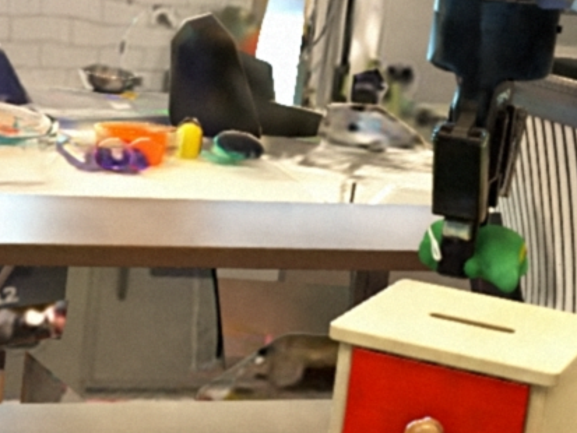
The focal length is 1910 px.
how far away is the surface at (524,379) from the camera in this shot
=> ~1.15 m.
The surface at (530,171) or the wooden chest at (514,338), which one's closer?
=> The wooden chest at (514,338).
Camera distance of the green toy at (503,261)?
=> ~1.16 m.
